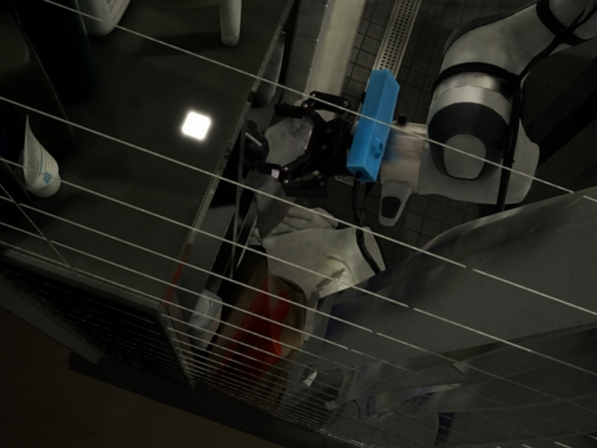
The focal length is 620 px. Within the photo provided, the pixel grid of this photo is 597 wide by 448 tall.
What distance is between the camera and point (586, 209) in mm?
338

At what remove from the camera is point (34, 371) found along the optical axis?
4.670ft

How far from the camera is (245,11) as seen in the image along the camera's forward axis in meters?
0.641

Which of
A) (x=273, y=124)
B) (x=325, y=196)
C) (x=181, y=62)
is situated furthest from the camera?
(x=273, y=124)

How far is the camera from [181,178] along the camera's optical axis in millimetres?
572

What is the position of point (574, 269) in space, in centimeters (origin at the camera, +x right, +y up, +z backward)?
(14.4, -2.4, -32.3)

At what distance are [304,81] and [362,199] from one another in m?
0.673

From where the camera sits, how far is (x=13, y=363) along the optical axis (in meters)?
1.424

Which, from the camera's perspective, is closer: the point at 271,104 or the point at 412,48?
the point at 271,104

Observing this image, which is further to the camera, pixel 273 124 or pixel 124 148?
pixel 273 124

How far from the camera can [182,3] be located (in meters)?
0.635

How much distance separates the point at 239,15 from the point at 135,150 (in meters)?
0.162

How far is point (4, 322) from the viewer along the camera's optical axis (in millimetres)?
1450

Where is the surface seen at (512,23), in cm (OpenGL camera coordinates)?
(23.6, 22.1, -68.3)

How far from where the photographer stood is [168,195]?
22.28 inches

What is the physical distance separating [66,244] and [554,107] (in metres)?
1.148

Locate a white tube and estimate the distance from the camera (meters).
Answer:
(231, 20), 0.581 meters

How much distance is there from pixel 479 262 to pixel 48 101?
0.344 meters
